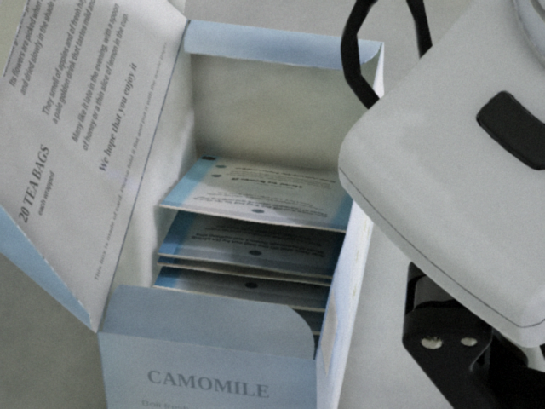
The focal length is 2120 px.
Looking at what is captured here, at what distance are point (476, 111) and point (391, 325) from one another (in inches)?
10.33

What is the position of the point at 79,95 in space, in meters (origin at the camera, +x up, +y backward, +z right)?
(0.033, -0.646, -0.059)

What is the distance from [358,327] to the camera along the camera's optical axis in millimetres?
722

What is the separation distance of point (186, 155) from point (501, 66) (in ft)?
0.903

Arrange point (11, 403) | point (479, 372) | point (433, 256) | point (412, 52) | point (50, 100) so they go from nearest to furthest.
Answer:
1. point (433, 256)
2. point (479, 372)
3. point (50, 100)
4. point (11, 403)
5. point (412, 52)

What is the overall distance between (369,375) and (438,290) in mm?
136

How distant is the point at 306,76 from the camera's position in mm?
710

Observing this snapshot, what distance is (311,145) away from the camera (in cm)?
73.8

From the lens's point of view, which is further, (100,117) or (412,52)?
(412,52)

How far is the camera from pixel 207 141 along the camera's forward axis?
2.450 ft

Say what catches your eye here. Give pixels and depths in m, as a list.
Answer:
- boxed tea sachet [282, 200]: 0.696 m

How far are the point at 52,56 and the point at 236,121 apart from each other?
10.9 centimetres

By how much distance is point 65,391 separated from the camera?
70.8 cm

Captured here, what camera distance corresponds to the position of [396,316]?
72.4cm

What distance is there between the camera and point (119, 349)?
0.623 m

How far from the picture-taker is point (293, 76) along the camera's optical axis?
2.334 feet

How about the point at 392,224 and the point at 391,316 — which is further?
the point at 391,316

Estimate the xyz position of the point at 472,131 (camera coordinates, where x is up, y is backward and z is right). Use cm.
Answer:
(1.6, -46.5, 4.4)
